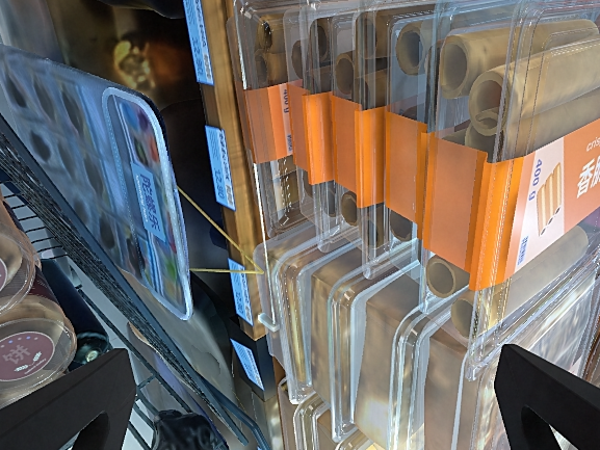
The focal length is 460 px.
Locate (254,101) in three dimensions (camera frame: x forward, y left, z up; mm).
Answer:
(388, 37, 102)

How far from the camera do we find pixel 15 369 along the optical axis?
20.01 inches

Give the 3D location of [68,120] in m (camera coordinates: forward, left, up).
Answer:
(0.720, 0.348, 0.157)

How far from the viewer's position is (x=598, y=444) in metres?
0.071

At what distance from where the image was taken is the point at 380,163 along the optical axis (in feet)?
1.088

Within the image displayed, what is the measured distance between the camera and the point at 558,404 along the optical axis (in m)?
0.082

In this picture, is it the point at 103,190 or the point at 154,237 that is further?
the point at 103,190

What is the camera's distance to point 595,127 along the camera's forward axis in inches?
10.52

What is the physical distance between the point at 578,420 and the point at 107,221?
77.9 centimetres

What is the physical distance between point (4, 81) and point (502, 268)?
2.953 feet

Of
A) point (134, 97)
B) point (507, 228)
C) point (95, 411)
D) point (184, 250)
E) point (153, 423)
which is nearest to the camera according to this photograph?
point (95, 411)

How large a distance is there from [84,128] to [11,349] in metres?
0.325

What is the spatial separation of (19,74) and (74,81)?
210 mm

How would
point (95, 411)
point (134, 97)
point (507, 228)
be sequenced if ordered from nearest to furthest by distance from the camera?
point (95, 411) → point (507, 228) → point (134, 97)

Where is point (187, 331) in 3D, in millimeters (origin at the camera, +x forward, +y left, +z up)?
(849, 205, -196)

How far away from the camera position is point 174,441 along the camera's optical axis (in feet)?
1.999

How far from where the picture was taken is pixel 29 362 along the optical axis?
515 millimetres

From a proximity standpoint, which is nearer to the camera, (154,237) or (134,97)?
(134,97)

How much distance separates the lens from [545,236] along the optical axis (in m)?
0.268

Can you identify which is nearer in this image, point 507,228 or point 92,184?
point 507,228

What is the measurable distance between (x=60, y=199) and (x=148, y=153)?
0.130 m

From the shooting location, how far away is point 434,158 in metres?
0.260

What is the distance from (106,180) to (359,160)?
0.495m
